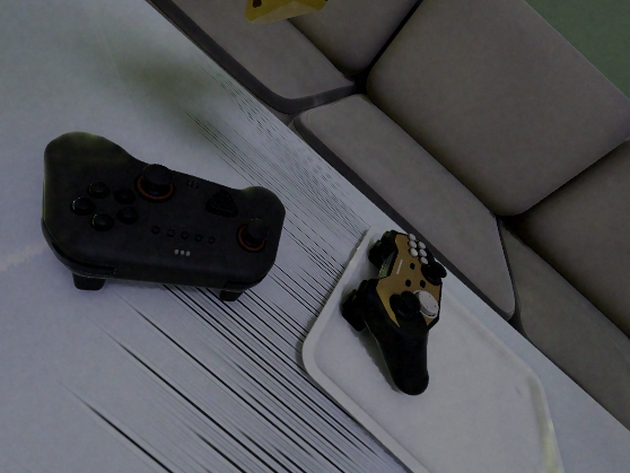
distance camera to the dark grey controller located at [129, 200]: 147 millimeters
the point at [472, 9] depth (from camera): 776 millimeters
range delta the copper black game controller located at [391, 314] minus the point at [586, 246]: -711 millimeters
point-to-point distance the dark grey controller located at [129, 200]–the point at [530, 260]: 1165 millimeters
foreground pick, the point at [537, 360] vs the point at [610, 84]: The point at [537, 360]
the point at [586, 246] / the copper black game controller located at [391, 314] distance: 1090 millimeters
